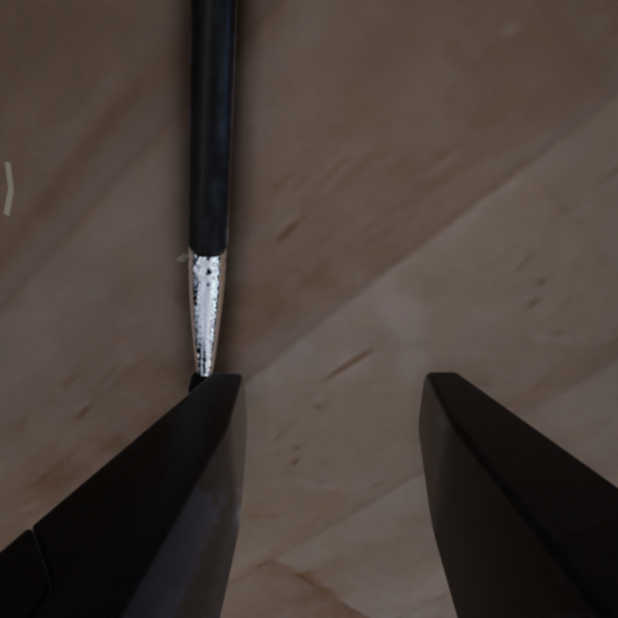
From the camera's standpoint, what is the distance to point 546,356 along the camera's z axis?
126mm

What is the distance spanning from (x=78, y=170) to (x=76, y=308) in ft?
0.093

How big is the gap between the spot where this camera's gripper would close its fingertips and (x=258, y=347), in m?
0.042

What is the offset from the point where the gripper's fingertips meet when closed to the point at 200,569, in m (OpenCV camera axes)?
(-0.013, 0.013, -0.025)

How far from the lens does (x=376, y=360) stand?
0.127m

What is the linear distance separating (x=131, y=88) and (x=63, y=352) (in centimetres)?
5.6

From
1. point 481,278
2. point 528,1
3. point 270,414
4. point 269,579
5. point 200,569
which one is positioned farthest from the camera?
point 269,579

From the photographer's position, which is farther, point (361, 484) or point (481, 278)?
point (361, 484)

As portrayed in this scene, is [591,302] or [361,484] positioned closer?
[591,302]

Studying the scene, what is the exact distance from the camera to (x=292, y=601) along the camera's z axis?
0.178m

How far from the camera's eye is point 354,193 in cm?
10.7

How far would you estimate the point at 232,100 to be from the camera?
0.094 meters

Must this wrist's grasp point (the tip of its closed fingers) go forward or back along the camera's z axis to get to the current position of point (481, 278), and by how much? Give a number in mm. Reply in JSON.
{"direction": "forward", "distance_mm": 30}

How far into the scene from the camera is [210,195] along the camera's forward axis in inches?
3.92

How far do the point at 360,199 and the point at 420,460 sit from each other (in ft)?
0.216

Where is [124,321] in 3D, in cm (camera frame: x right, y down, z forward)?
(-3.5, 0.2, 12.3)

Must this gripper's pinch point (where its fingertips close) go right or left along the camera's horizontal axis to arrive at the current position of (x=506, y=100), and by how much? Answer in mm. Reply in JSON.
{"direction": "right", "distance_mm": 27}

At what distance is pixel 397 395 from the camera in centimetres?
13.3

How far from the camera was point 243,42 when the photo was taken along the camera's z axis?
3.66 inches

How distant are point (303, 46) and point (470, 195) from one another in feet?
0.118

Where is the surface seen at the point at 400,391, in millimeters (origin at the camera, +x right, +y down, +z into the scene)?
(19, 17, 132)

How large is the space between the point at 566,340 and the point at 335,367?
4.5 cm

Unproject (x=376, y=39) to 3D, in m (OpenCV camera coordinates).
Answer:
(0.010, -0.039, 0.093)

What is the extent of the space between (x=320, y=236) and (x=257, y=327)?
0.023 m

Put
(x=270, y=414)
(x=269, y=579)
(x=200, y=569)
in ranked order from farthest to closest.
(x=269, y=579)
(x=270, y=414)
(x=200, y=569)

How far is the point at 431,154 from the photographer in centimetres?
10.2
